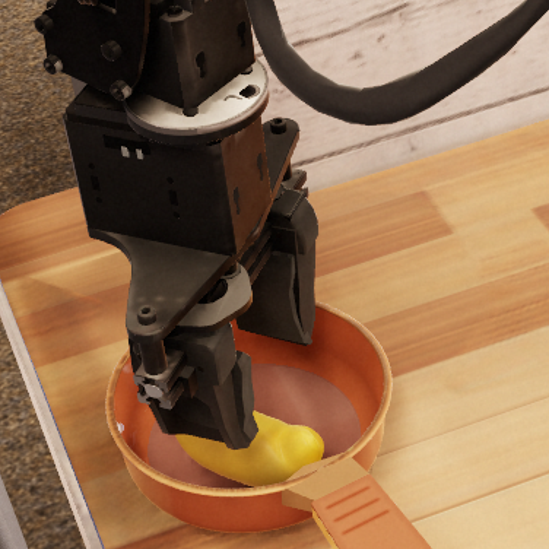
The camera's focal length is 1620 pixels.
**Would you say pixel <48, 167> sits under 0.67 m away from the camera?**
nope

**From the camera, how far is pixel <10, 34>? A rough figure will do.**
around 1.7 m

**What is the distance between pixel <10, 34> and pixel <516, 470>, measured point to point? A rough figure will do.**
around 1.3 m

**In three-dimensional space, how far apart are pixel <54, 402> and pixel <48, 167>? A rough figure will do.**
around 1.0 m

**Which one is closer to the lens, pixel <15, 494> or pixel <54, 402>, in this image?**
pixel <54, 402>

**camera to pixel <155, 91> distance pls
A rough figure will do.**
around 0.4 m

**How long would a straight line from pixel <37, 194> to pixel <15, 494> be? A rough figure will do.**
around 0.4 m

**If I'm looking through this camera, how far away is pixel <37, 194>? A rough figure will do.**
around 1.5 m

